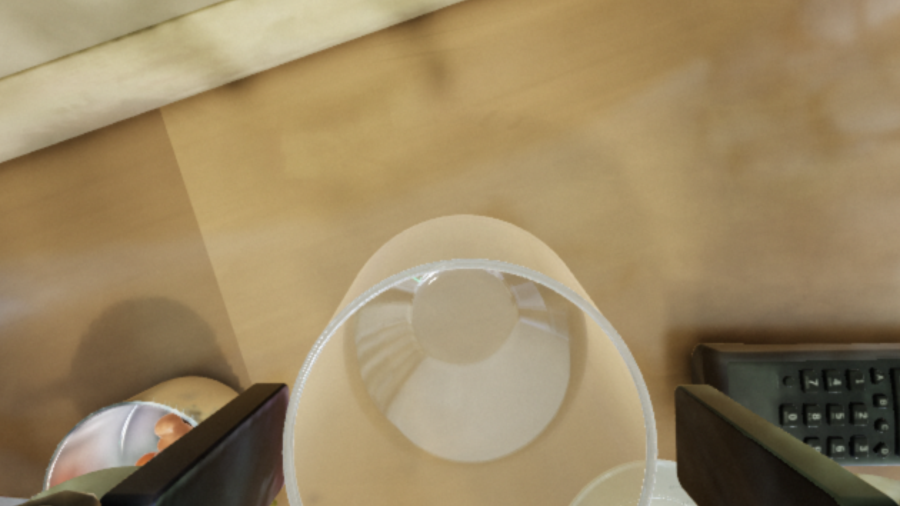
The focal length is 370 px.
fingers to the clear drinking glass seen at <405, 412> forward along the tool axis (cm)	6
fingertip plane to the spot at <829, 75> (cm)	8
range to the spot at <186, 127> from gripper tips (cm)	19
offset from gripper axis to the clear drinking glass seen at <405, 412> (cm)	3 left; 3 down
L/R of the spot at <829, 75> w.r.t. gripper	right
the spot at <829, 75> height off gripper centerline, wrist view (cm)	12 up
